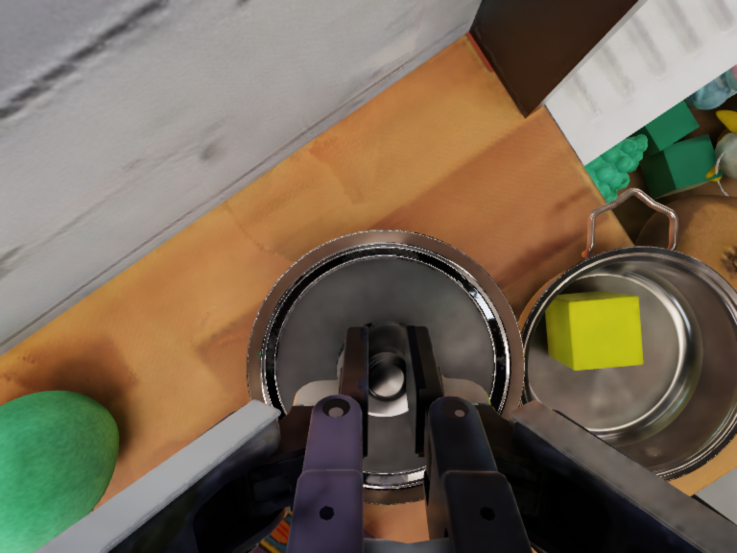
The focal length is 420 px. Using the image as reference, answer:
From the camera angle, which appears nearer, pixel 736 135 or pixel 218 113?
pixel 218 113

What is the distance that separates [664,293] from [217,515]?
20.9cm

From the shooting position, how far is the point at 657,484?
7.8cm

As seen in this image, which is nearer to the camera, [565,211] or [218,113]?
[218,113]

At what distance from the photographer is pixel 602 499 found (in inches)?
3.13

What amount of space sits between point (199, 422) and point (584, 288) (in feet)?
0.651

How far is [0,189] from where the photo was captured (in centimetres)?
10.0

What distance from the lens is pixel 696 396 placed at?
0.640 ft

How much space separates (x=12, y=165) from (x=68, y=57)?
0.034 m

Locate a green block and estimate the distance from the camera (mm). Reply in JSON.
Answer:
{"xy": [669, 165], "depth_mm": 273}

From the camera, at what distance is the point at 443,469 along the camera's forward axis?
82 millimetres

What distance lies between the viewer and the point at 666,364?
203 mm

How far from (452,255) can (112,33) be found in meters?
0.113

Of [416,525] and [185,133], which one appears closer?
[185,133]

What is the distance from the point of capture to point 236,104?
0.130 m

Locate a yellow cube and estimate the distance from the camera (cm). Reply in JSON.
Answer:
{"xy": [582, 334], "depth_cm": 17.4}

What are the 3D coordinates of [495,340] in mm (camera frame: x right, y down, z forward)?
(47, 23, 155)

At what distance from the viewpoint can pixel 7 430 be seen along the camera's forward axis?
16.1 cm

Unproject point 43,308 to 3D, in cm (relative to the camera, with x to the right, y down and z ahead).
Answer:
(-14.3, 1.4, 18.5)
